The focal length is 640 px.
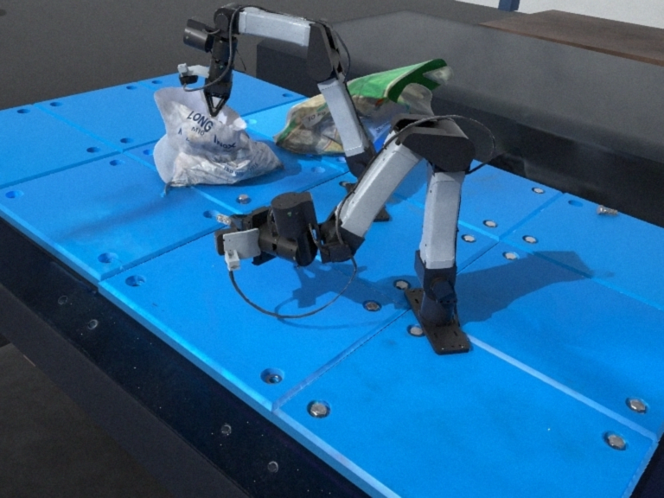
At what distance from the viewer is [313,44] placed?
4.829 feet

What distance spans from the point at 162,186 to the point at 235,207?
0.219 m

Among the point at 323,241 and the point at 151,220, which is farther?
the point at 151,220

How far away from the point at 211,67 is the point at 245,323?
71.2cm

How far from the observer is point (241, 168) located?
5.463 feet

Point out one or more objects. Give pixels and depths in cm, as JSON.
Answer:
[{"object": "white sack", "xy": [207, 150], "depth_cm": 163.2}]

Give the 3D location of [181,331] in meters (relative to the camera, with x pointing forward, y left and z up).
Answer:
(1.188, 0.278, -0.153)

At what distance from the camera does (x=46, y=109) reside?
2061 millimetres

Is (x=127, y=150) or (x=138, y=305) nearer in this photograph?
(x=138, y=305)

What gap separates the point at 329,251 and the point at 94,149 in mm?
1052

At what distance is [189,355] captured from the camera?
1.161m

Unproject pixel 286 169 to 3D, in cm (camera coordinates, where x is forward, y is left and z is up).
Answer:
(182.6, 12.9, 22.8)

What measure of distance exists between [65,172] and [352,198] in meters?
0.958

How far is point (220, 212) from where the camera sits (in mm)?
1582

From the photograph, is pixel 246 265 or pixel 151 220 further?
pixel 151 220

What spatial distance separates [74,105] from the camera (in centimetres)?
211.1

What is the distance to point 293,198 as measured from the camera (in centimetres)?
109.0

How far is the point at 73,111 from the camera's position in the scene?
2058 millimetres
